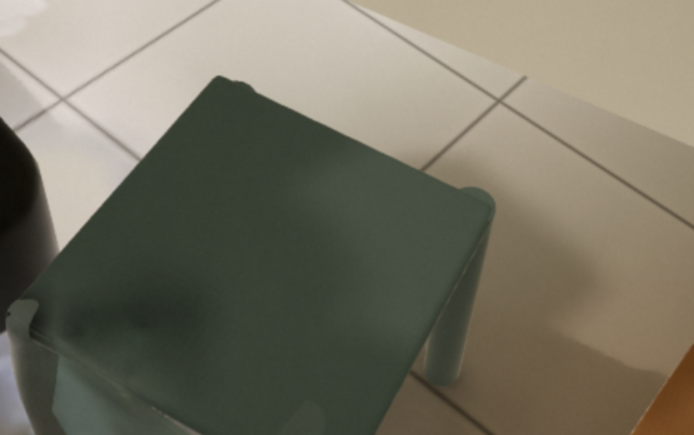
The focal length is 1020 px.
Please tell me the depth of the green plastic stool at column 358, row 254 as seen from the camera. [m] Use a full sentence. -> In this image, the depth of the green plastic stool at column 358, row 254 is roughly 0.804m.
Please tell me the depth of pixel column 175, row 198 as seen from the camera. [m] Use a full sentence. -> In this image, the depth of pixel column 175, row 198 is roughly 0.822m.
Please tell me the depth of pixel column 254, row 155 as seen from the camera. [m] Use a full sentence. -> In this image, the depth of pixel column 254, row 155 is roughly 0.854m.
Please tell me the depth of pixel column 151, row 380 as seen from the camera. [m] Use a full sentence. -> In this image, the depth of pixel column 151, row 380 is roughly 0.728m.
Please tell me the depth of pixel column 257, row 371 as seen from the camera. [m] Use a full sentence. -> In this image, the depth of pixel column 257, row 371 is roughly 0.738m.
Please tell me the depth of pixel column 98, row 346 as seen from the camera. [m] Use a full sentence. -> In this image, the depth of pixel column 98, row 346 is roughly 0.741m.
